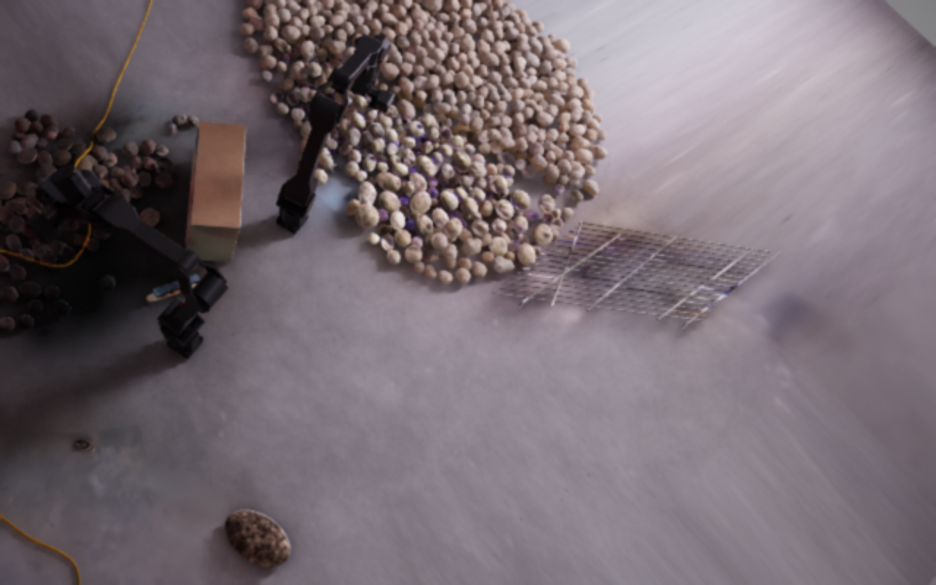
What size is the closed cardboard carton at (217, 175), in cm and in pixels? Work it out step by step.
True size ≈ 36.5 cm
Edge pixels: (210, 259), (223, 123)
Size in pixels = √((223 − 210)² + (259 − 123)²) = 137 px
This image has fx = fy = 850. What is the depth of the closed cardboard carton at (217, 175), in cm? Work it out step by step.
Depth = focal length × true size / size in pixels = 850 × 36.5 / 137 = 226.5 cm
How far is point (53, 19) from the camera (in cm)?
249.4
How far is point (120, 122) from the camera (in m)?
2.40
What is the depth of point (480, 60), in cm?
281.3
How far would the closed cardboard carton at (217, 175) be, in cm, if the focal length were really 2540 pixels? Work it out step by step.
Depth = focal length × true size / size in pixels = 2540 × 36.5 / 137 = 676.7 cm
